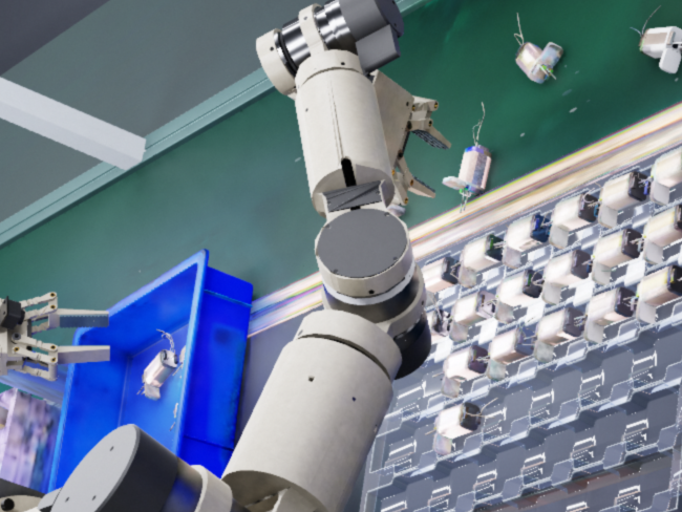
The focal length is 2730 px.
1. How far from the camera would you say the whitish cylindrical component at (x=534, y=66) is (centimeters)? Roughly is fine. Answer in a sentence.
Seen from the camera, the whitish cylindrical component at (x=534, y=66) lies at a depth of 268 centimeters.
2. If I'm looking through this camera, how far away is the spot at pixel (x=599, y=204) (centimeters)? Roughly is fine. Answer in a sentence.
From the lens, the spot at pixel (x=599, y=204) is about 251 centimeters away.
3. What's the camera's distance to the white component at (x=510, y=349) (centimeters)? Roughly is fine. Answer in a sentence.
The range from the camera to the white component at (x=510, y=349) is 251 centimeters.
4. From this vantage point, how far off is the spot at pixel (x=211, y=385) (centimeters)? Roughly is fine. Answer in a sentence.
Seen from the camera, the spot at pixel (x=211, y=385) lies at a depth of 297 centimeters.
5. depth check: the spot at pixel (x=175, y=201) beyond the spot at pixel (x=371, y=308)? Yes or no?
yes
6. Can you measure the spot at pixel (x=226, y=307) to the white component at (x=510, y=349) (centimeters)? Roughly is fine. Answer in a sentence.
distance from the spot at pixel (x=226, y=307) to the white component at (x=510, y=349) is roughly 57 centimeters
